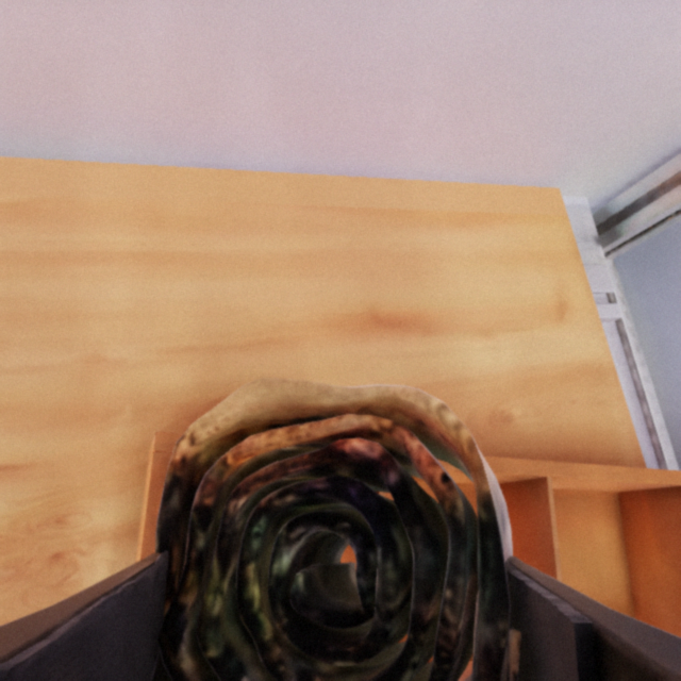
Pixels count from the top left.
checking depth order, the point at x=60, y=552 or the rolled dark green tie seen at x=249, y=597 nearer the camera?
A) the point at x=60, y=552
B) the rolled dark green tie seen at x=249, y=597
B) the rolled dark green tie seen at x=249, y=597
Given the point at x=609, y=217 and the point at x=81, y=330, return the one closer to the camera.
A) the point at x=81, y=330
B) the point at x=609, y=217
A) the point at x=81, y=330
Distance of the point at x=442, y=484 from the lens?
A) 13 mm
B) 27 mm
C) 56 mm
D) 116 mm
D) 116 mm
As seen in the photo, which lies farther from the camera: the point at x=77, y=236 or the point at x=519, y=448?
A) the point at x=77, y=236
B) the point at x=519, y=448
B) the point at x=519, y=448
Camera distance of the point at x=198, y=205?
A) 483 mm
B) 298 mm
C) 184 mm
B) 298 mm
